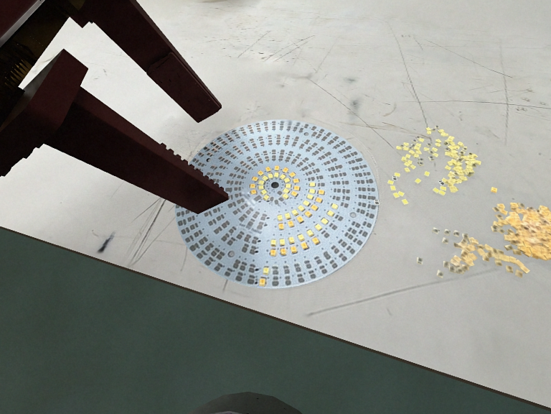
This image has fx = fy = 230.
The pale blue round disc seen at (286, 230) sits 14.6 centimeters from the camera.
A straight line from the point at (80, 103) to the pale blue round disc seen at (286, 230) would be 11.0 centimeters long.
From the point at (548, 212) to the point at (445, 182) it is 5.7 centimeters.
Relative to the point at (80, 103), the point at (300, 195) is further back by 9.0 centimeters.
